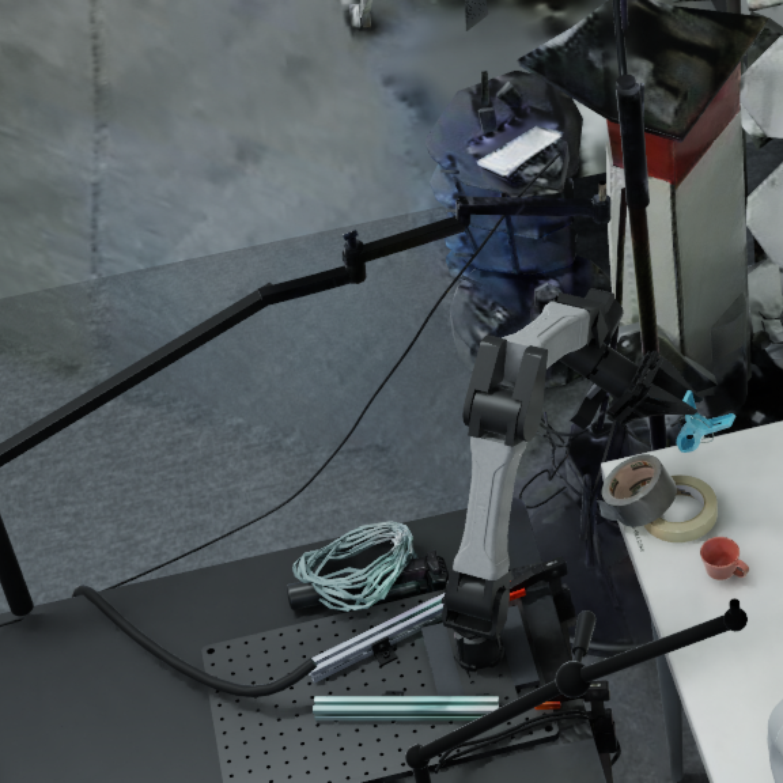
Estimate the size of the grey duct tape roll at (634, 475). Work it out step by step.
Actual size ≈ 11.9 cm
Opposite edges: (603, 516), (667, 470)
Apparent size = √((667 − 603)² + (516 − 470)²) = 79 px
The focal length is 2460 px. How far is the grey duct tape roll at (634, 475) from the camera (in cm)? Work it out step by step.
Depth = focal length × actual size / apparent size = 2460 × 11.9 / 79 = 370.6 cm
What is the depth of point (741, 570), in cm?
363.4
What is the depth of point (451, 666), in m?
3.433
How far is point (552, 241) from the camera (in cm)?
509.6
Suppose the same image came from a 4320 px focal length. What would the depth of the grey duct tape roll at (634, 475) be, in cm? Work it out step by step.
Depth = focal length × actual size / apparent size = 4320 × 11.9 / 79 = 650.7 cm
